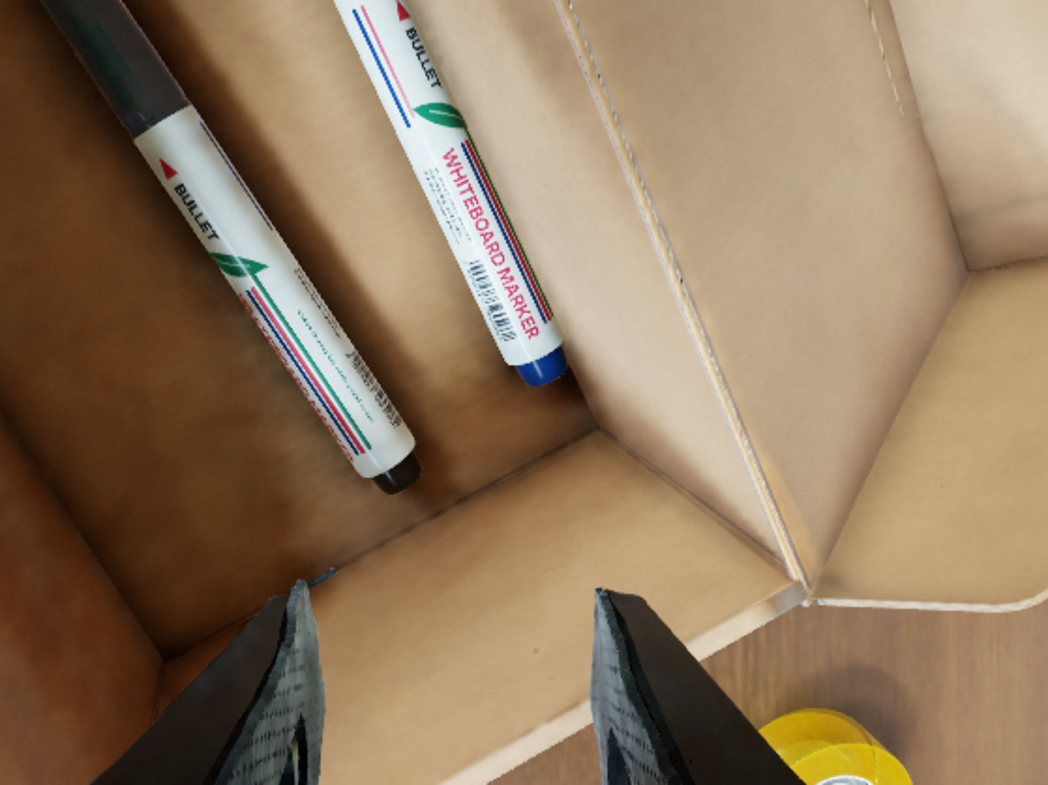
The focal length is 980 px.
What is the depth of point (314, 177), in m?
0.23
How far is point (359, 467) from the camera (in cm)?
23.7
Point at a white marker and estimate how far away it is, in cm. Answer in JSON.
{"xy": [484, 231], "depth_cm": 22.7}
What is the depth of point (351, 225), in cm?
23.7
